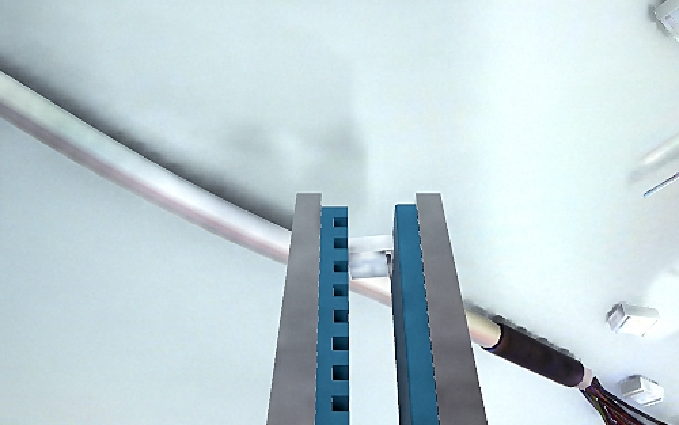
Does the camera see the white connector housing located at (x=628, y=317) from a shorter distance than the cable harness located at (x=7, y=106)? Write 1 for yes and 0 for no. Answer: 0
What's farther from the viewpoint: pixel (x=26, y=116) or pixel (x=436, y=357)? Answer: Pixel (x=26, y=116)
What depth does the camera see pixel (x=598, y=405) at? Answer in cm. Answer: 17.9 centimeters
Depth of pixel (x=321, y=318) from the viewer? Answer in cm. Answer: 8.7 centimeters
how far is the cable harness located at (x=7, y=106) from pixel (x=436, y=357) in real life
Answer in cm. Answer: 7.2 centimeters
What's the depth to pixel (x=326, y=213)? Answer in cm. Answer: 10.0 centimeters
